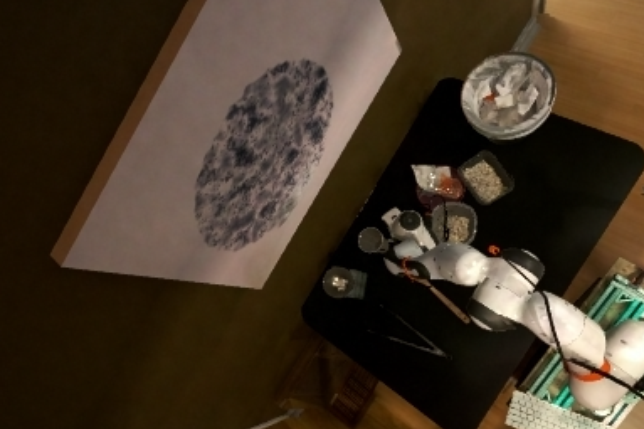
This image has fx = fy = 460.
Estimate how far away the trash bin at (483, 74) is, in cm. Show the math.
Actual size ≈ 29.4 cm
Edge pixels: (478, 64), (539, 125)
Size in pixels = √((539 − 478)² + (125 − 64)²) = 86 px
Depth = focal length × actual size ÷ size in pixels = 460 × 29.4 ÷ 86 = 157.3 cm
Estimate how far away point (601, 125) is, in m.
2.274
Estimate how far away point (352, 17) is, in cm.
118.1
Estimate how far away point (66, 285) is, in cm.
96.6
